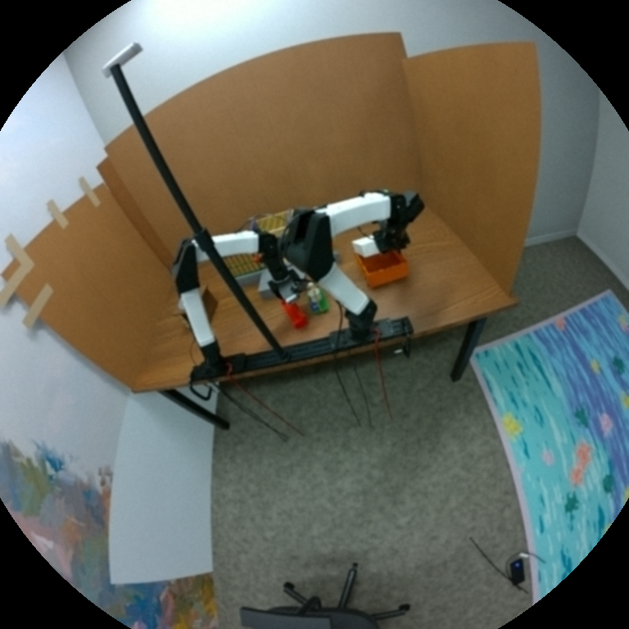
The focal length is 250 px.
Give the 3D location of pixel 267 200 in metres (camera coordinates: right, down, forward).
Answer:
(-0.238, -0.576, 1.162)

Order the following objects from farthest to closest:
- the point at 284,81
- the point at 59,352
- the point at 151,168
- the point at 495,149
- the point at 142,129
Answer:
the point at 151,168 > the point at 284,81 > the point at 59,352 > the point at 495,149 > the point at 142,129

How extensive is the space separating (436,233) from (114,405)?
1.67 m

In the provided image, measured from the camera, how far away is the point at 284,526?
1.00 metres

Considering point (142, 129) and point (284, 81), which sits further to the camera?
point (284, 81)

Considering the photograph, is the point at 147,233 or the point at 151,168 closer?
the point at 151,168

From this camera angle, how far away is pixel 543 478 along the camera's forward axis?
710 mm

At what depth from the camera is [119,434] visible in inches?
30.85

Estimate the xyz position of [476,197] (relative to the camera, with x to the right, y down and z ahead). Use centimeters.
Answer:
(58.8, -42.4, 71.1)

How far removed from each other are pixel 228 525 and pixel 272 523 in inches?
11.50

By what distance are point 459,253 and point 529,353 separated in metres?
0.96

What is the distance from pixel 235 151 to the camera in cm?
95.3

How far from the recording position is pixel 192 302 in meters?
0.64

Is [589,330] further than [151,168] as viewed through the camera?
Yes

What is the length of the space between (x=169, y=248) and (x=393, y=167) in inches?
52.08

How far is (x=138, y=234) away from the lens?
46.04 inches

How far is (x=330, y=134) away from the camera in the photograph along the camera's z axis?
94.2cm

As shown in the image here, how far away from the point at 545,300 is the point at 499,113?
165.3 centimetres

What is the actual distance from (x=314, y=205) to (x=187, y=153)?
707mm

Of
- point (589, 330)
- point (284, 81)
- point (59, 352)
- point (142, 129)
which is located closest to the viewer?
point (142, 129)

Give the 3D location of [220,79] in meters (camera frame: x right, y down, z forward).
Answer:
(-0.402, -1.009, 0.682)

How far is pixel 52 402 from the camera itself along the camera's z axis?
0.52 metres

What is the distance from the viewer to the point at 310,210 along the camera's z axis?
442 millimetres
